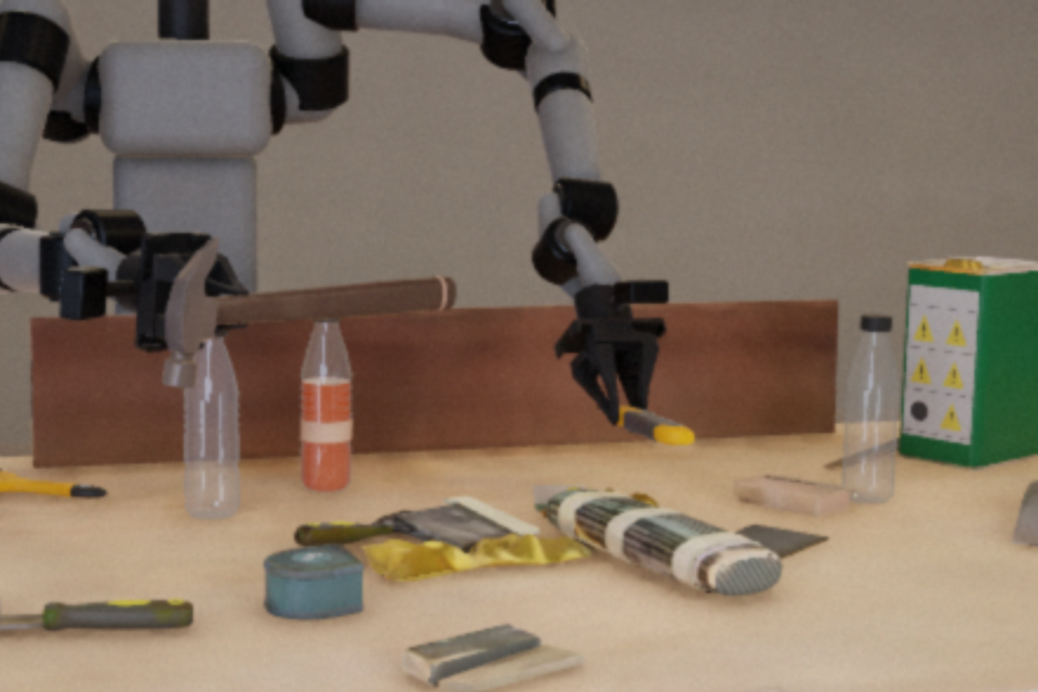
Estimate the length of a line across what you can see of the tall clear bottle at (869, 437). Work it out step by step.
Real size: about 18.2 cm
Edges: (866, 503), (876, 332)
Size in pixels = sqrt((876 - 866)^2 + (503 - 332)^2) = 171 px
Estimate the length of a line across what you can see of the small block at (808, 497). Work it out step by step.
Real size: about 12.1 cm
Edges: (734, 486), (849, 504)
Size in pixels = sqrt((849 - 734)^2 + (504 - 486)^2) = 116 px
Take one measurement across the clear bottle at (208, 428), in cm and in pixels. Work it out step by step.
Real size: about 5.1 cm
Edges: (185, 428), (237, 428)
Size in pixels = 237 - 185 = 52 px
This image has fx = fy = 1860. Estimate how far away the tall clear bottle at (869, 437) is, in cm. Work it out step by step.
Depth = focal length * real size / size in pixels = 1860 * 18.2 / 171 = 198.0 cm
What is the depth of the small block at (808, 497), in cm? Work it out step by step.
Depth = focal length * real size / size in pixels = 1860 * 12.1 / 116 = 194.0 cm
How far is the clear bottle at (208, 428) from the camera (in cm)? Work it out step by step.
Depth = focal length * real size / size in pixels = 1860 * 5.1 / 52 = 182.4 cm
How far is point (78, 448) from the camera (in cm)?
211.3
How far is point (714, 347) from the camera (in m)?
2.318
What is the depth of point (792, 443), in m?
2.311
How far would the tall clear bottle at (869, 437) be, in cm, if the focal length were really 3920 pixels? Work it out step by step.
Depth = focal length * real size / size in pixels = 3920 * 18.2 / 171 = 417.2 cm
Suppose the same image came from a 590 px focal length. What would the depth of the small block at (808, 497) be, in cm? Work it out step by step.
Depth = focal length * real size / size in pixels = 590 * 12.1 / 116 = 61.5 cm
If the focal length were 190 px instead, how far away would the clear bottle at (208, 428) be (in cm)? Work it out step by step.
Depth = focal length * real size / size in pixels = 190 * 5.1 / 52 = 18.6 cm
